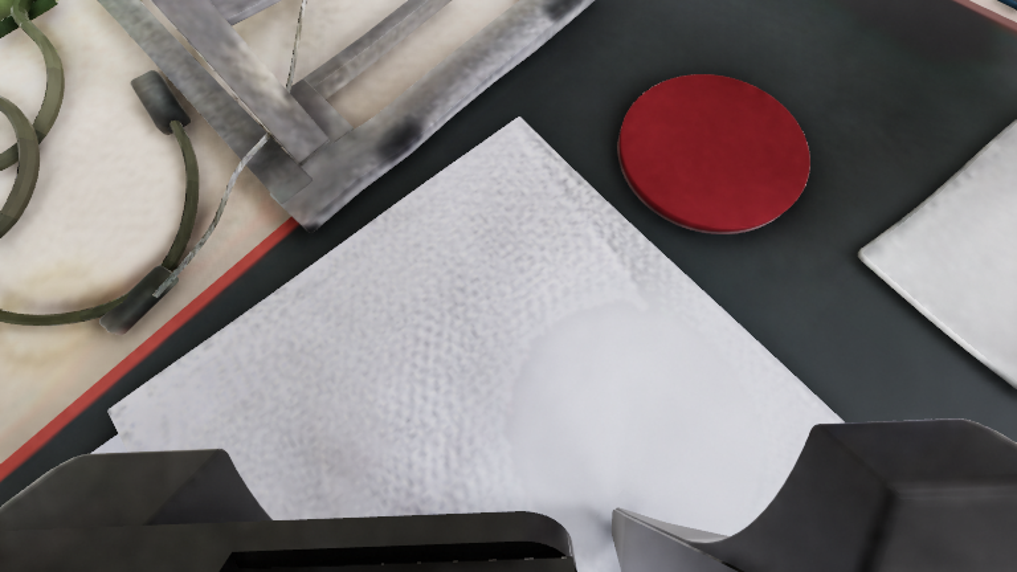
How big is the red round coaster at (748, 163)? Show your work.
Physical size ≈ 8.5 cm
Edges: (622, 124), (805, 185)
Apparent size = √((805 − 622)² + (185 − 124)²) = 193 px
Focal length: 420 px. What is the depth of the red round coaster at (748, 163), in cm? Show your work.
Distance from the camera = focal length × physical size ÷ apparent size = 420 × 8.5 ÷ 193 = 18.5 cm
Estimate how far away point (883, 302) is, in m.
0.175
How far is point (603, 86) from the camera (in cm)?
21.7
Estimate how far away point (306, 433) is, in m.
0.161
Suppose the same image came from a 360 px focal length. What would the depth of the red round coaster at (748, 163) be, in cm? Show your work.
Distance from the camera = focal length × physical size ÷ apparent size = 360 × 8.5 ÷ 193 = 15.9 cm
